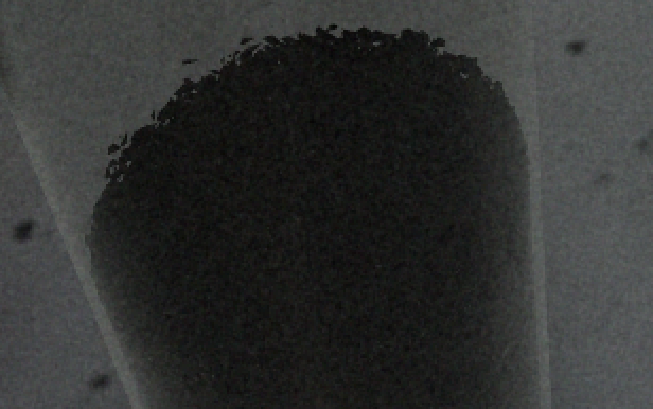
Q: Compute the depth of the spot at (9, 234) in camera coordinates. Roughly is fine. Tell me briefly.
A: Depth: 32 cm.
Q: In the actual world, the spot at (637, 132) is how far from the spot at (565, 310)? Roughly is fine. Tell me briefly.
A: It's about 5 cm.
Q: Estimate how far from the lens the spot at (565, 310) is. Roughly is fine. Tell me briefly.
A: I'd estimate 29 cm.
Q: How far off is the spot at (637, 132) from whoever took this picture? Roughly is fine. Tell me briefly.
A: I'd say 32 cm.
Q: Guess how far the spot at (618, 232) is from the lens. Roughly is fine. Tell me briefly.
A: 30 cm or so.
